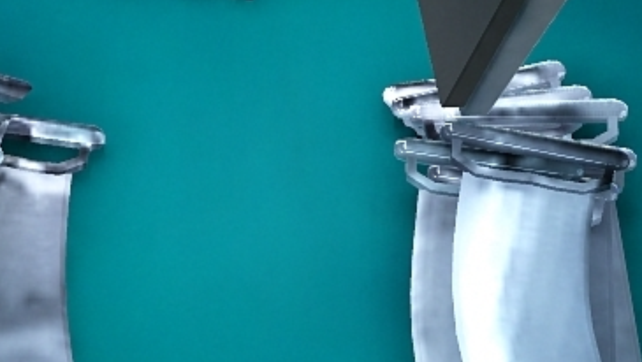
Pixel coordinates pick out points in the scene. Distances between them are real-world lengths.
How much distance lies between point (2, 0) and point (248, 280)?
75 mm

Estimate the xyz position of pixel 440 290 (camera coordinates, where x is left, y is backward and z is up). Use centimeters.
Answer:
(-2.0, -62.5, -1.8)

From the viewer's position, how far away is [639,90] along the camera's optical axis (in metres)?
0.674

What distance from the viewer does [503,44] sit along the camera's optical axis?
0.481 m

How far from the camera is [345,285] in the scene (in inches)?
25.27

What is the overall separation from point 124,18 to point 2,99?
0.134 ft

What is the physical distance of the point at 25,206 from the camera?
643mm

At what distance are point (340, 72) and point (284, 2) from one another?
19 millimetres

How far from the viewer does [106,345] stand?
0.630 meters

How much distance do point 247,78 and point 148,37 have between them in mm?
20

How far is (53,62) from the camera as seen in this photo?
0.666 meters

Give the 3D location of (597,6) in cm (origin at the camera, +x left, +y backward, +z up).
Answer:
(-5.1, -68.6, 3.2)

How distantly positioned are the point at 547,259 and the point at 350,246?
3.8 cm

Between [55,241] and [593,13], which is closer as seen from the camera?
[55,241]

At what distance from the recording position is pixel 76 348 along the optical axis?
629 mm

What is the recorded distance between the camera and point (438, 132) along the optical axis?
65.7 centimetres

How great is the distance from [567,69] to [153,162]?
0.079m

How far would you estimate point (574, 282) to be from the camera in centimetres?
62.6

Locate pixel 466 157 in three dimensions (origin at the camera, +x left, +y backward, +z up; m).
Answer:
(-0.025, -0.641, 0.004)
